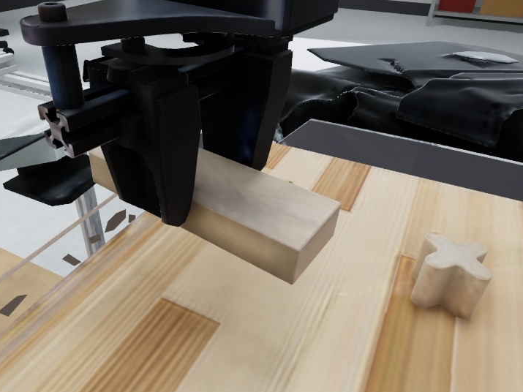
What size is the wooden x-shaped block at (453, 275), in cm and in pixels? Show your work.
True size ≈ 3.4 cm
Endpoints: (414, 265), (487, 285)
Size in the image = √((487 - 414)² + (285 - 265)²) = 76 px
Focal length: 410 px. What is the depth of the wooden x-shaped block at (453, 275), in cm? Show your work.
Distance from the camera = focal length × true size / size in the image = 410 × 3.4 / 76 = 18.3 cm
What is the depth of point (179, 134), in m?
0.106
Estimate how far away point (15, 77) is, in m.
0.474
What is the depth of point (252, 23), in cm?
8.8
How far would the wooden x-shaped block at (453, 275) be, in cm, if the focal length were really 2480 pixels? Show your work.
Distance from the camera = focal length × true size / size in the image = 2480 × 3.4 / 76 = 110.9 cm
